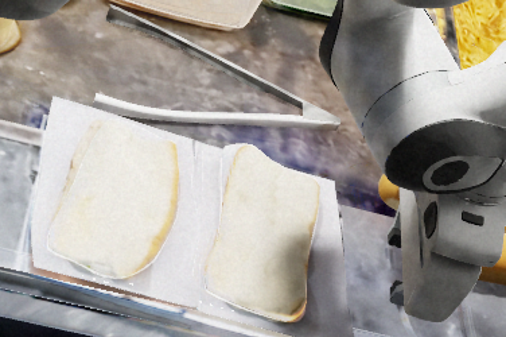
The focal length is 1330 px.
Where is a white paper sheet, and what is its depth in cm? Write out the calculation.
Position in the image: (63, 157)
Opposite edges: (37, 180), (198, 221)
Apparent size = √((198 − 37)² + (221 − 180)²) = 166 px
Physical size ≈ 16.0 cm
Distance from the camera = focal length × physical size / apparent size = 1330 × 16.0 / 166 = 128.2 cm
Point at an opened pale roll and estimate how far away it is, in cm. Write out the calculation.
Position in the image: (105, 212)
Opposite edges: (75, 178), (173, 225)
Apparent size = √((173 − 75)² + (225 − 178)²) = 109 px
Physical size ≈ 10.3 cm
Distance from the camera = focal length × physical size / apparent size = 1330 × 10.3 / 109 = 125.7 cm
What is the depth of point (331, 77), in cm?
114.6
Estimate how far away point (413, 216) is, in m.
1.24
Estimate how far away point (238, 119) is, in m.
1.40
